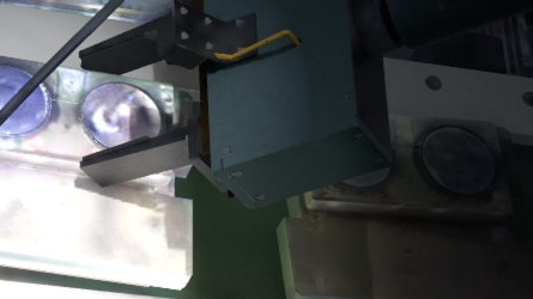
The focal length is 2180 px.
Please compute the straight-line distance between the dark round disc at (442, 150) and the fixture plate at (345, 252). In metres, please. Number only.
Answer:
0.09
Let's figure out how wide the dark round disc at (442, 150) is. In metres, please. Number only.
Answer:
0.05
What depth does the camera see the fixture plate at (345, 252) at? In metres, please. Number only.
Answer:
1.22
